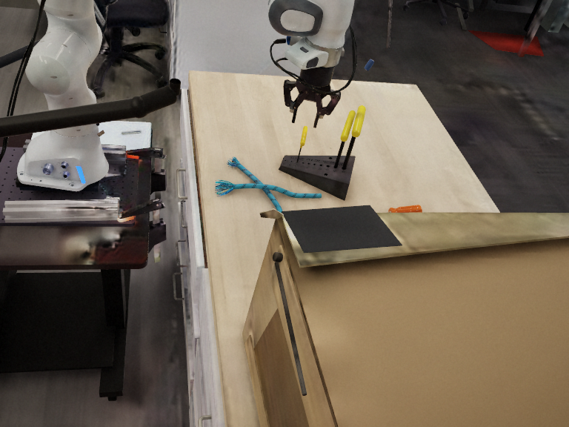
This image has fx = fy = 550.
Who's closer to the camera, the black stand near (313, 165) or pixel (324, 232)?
pixel (324, 232)
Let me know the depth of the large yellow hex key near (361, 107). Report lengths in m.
1.39
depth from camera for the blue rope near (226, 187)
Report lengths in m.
1.37
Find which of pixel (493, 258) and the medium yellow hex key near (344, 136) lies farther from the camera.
medium yellow hex key near (344, 136)
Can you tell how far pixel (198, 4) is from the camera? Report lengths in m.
2.79
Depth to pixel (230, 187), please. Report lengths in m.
1.37
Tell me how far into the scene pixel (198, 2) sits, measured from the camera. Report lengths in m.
2.78
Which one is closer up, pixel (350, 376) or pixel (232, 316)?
pixel (350, 376)
